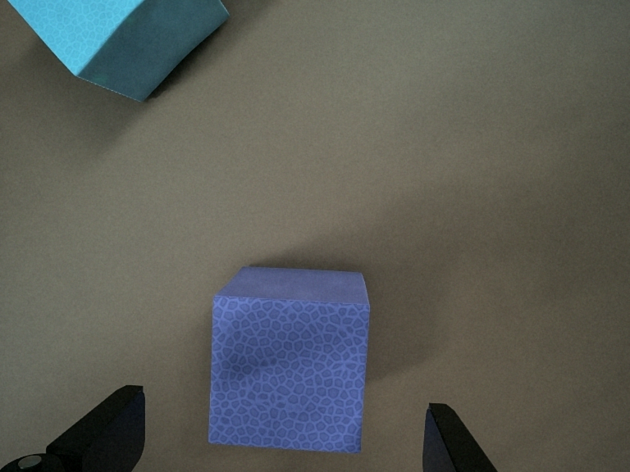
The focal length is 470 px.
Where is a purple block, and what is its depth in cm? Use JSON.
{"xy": [299, 375], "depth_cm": 18.0}
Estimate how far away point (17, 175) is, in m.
0.237
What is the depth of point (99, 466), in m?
0.119
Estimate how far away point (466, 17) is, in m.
0.220
